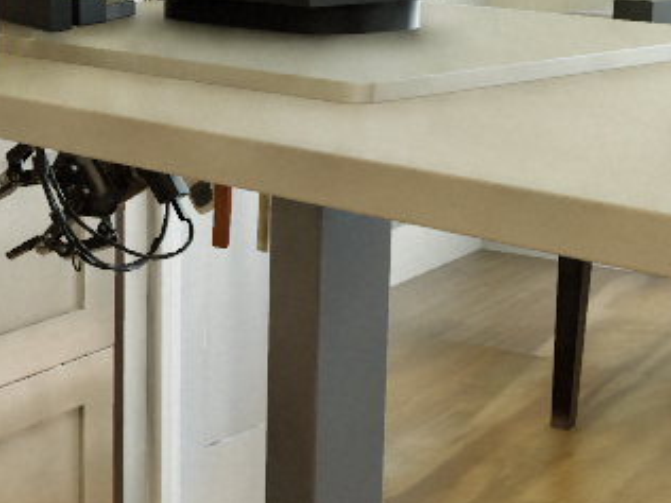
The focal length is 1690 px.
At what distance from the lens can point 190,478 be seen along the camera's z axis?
219.5 cm

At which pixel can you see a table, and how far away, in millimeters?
[580,270], 2934 millimeters

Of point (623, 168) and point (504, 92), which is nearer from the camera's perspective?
point (623, 168)

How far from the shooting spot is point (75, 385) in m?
1.900

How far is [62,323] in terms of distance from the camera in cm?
186.1

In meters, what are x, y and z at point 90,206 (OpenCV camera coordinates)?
(-0.236, -0.043, 1.620)

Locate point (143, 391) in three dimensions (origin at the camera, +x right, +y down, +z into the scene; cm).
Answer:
(-23.5, 17.1, 206.2)

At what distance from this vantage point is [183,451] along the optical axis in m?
2.173

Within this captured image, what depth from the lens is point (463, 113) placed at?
2.876 feet

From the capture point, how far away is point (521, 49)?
3.509ft

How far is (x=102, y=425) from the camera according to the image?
195.7 cm

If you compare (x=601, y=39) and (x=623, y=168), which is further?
(x=601, y=39)

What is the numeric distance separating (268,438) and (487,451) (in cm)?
146.1

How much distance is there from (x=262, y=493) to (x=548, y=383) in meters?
1.074

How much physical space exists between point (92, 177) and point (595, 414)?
1.684m

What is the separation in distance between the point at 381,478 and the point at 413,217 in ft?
2.741

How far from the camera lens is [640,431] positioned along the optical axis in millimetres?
3022

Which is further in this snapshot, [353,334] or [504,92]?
[353,334]
